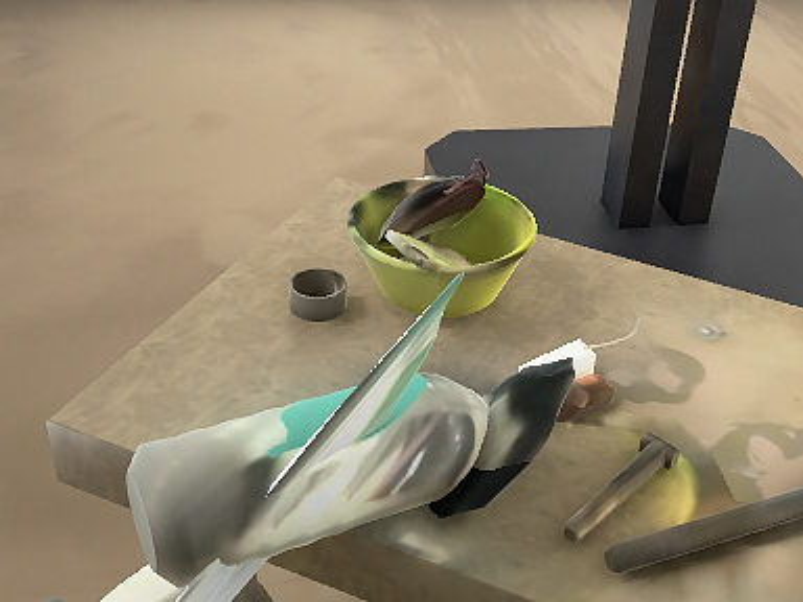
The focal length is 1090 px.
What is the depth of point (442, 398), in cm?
83.8
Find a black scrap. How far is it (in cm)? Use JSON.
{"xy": [513, 429], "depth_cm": 85.8}
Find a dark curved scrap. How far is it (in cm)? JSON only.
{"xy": [446, 197], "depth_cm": 109.4}
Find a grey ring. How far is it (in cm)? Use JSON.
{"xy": [302, 302], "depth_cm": 105.9}
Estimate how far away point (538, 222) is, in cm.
159.1
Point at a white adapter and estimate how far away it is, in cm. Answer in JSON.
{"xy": [586, 354], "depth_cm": 99.1}
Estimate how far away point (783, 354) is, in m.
1.104
